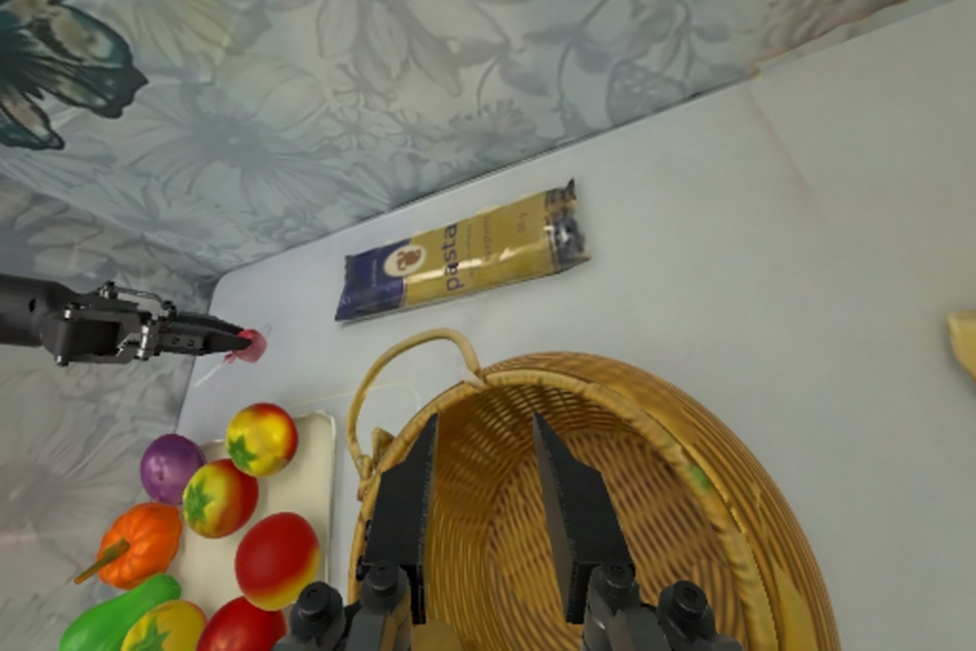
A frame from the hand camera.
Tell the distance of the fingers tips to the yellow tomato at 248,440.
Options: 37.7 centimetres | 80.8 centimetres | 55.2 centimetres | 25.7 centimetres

37.7 centimetres

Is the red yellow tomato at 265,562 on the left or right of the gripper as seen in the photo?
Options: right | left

left

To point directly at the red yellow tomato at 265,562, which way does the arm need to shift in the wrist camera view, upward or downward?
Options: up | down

down

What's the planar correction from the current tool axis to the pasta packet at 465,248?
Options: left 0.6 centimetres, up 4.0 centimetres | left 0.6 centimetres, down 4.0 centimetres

left 0.6 centimetres, down 4.0 centimetres

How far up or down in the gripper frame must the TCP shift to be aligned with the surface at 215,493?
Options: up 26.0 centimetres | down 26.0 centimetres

down 26.0 centimetres

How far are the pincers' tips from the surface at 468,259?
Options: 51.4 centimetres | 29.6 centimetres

29.6 centimetres

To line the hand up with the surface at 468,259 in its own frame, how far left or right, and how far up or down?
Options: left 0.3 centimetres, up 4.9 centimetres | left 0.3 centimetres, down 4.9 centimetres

left 0.3 centimetres, down 4.9 centimetres

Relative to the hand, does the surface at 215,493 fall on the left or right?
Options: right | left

left

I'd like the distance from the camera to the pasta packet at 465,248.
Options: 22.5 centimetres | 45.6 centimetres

45.6 centimetres

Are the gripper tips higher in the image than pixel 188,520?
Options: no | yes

yes

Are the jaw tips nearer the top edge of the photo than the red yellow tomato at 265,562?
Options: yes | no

yes

